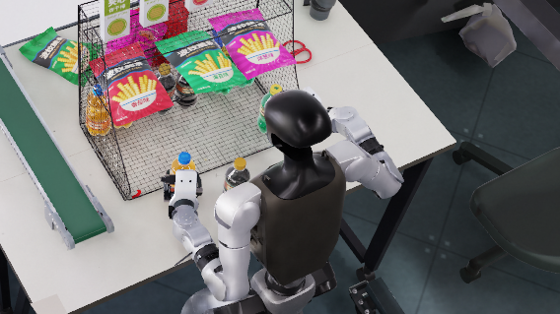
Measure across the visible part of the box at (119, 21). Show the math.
Physical span ~ 7.0 cm
Edge pixels: (100, 21), (130, 21)
Apparent span = 130 - 100 = 30 px
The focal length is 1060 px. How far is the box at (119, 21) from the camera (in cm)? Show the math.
Depth = focal length * physical span / apparent span = 1060 * 7.0 / 30 = 247.3 cm
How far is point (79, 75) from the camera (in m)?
2.532
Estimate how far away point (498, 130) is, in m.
3.899
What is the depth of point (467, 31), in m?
3.941
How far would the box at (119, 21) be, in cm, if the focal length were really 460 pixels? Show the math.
Depth = focal length * physical span / apparent span = 460 * 7.0 / 30 = 107.3 cm
